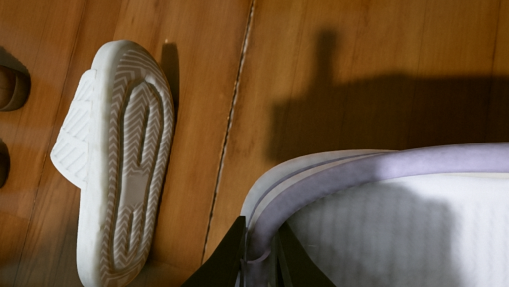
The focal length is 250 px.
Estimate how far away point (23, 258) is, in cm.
35.0
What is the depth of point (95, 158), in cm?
22.5
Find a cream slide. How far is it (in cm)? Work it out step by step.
Pixel: (104, 132)
Endpoints: (83, 285), (132, 41)
Span in the image = sqrt((132 - 83)^2 + (285 - 41)^2) = 249 px
True span ≈ 23.8 cm
Depth = focal length * true span / span in the image = 250 * 23.8 / 249 = 23.9 cm
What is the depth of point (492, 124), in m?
0.250
